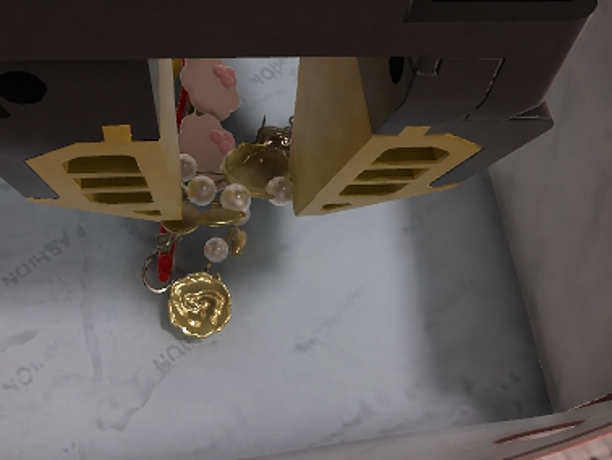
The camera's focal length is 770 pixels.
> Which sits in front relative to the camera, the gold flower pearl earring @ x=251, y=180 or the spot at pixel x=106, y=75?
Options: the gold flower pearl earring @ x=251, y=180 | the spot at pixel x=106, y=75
the spot at pixel x=106, y=75
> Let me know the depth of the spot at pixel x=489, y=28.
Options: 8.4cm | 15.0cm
8.4cm
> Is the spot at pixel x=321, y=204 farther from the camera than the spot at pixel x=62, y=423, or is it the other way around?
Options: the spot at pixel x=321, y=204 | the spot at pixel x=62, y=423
the spot at pixel x=62, y=423
